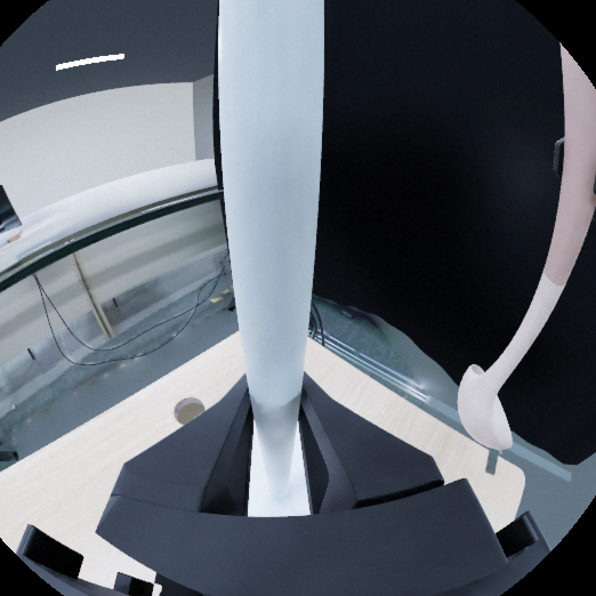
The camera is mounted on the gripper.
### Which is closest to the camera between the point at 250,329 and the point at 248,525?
the point at 248,525

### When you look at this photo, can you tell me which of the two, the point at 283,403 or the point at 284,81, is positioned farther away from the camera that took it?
the point at 283,403

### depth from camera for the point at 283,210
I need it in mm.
43 millimeters

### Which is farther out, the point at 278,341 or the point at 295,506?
the point at 295,506

